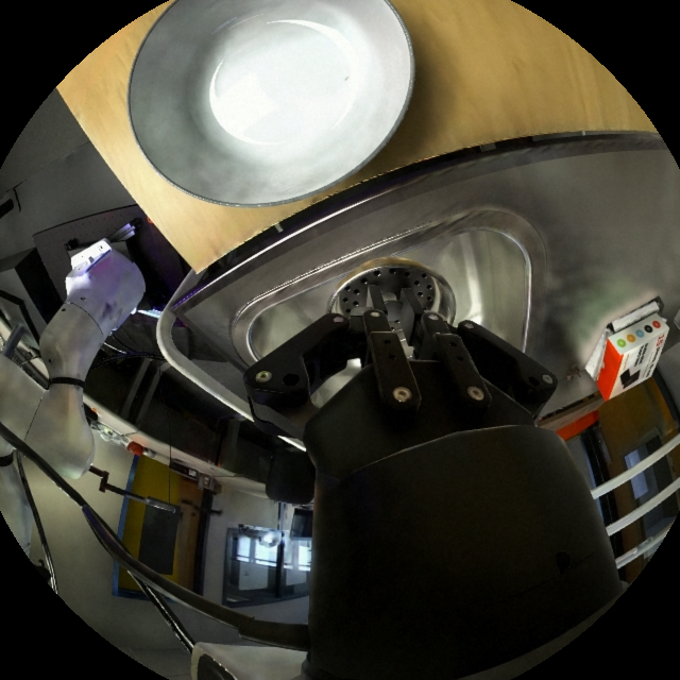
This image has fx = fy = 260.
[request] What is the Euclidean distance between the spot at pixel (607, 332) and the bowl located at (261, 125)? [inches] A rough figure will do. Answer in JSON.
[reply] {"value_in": 25}
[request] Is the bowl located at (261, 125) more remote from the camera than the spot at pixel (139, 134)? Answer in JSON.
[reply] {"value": true}
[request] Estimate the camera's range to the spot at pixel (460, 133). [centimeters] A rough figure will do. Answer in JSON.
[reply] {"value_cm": 16}
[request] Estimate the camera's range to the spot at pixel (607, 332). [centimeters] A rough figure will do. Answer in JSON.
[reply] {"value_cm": 33}
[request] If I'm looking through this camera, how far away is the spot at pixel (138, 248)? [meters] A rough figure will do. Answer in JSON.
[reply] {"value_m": 0.38}
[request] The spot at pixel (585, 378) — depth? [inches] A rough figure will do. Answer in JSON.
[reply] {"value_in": 17}
